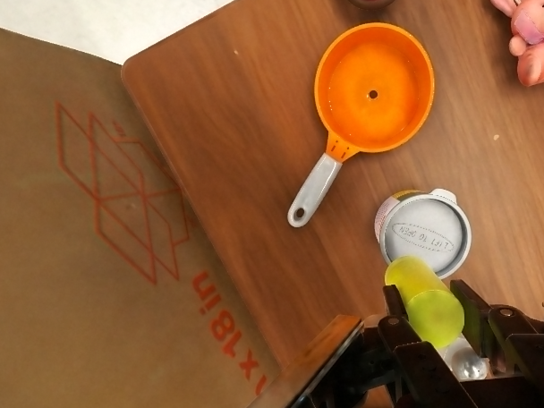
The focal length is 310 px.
How far off is the orange pan near (x=367, y=61) from the spot at pixel (x=123, y=256)?
Answer:
24.1 cm
how far away is the pink bunny plush toy near (x=539, y=21) from the camera in this shot
Answer:
19.3 cm
How do the orange pan near (x=367, y=61) and the spot at pixel (x=252, y=133) compare, which is closer to the camera?
Answer:
The orange pan near (x=367, y=61)
If you stretched a string from the pink bunny plush toy near (x=539, y=21) straight to the spot at pixel (x=133, y=195), how long would it be?
Answer:
34.3 cm
quick q: the spot at pixel (x=133, y=195) farther from cam than the spot at pixel (x=411, y=361)?
Answer:
Yes
Range to the spot at pixel (x=144, y=23)?
Answer:
110.8 cm
From this vantage point, how far off is the spot at pixel (x=127, y=148)?
Answer:
31.6 cm
Work out which of the spot at pixel (x=361, y=345) and the spot at pixel (x=123, y=256) is closer to the camera.
Answer:
The spot at pixel (x=361, y=345)
